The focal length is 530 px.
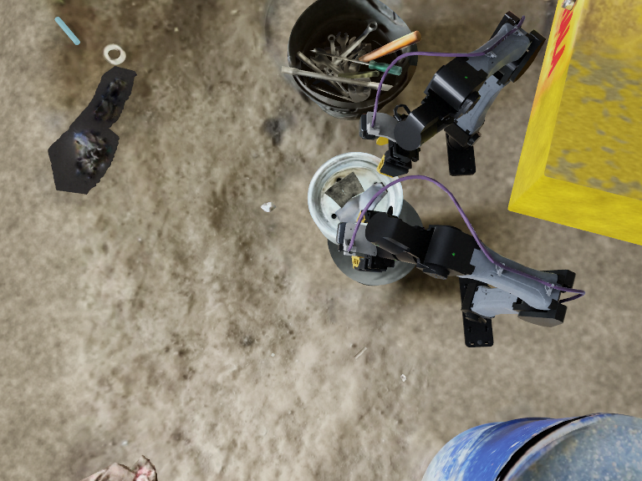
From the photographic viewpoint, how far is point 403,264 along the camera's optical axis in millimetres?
1198

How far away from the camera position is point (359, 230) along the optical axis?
0.99 m

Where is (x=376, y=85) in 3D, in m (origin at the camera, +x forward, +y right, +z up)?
(1.420, 0.148, 0.413)

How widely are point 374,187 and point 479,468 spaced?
590mm

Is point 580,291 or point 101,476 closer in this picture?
point 580,291

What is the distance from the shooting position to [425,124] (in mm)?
917

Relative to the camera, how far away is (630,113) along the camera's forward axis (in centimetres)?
117.3

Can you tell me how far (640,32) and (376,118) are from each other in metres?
0.68

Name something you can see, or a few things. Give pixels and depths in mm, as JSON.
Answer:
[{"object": "orange hammer handle", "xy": [397, 46], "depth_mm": 1388}, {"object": "dark rag", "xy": [77, 164], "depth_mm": 1536}, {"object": "dark grey sandpaper sheet", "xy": [338, 190], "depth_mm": 1160}, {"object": "long steel socket bar", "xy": [337, 78], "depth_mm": 1399}]

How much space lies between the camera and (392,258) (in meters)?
0.99

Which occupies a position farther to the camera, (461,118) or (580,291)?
(461,118)

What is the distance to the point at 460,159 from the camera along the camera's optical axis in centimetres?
145.3

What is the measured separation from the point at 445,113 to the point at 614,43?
562 mm

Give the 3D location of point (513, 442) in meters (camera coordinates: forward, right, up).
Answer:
(0.906, 0.327, -0.343)

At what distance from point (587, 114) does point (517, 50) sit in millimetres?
280

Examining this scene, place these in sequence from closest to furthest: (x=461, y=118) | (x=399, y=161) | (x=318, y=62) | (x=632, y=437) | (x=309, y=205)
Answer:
(x=632, y=437)
(x=399, y=161)
(x=309, y=205)
(x=461, y=118)
(x=318, y=62)

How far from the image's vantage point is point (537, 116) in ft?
4.56

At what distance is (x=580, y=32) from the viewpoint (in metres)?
1.22
